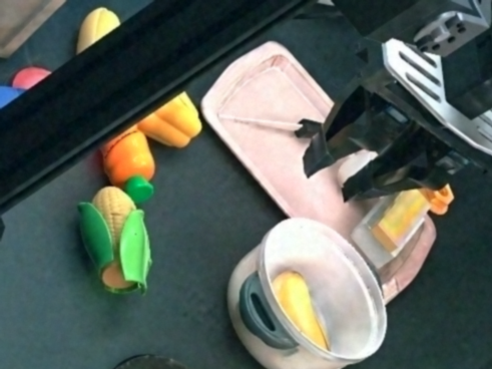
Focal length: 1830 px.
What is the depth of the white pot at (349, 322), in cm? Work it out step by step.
Real size: about 11.2 cm
Opposite edges: (251, 250), (361, 360)
Size in the image = sqrt((361 - 251)^2 + (360 - 250)^2) = 156 px
Distance from the camera = focal length * real size / size in the image = 1830 * 11.2 / 156 = 131.4 cm
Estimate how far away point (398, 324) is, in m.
1.46
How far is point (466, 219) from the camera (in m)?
1.60
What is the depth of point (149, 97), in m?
0.87
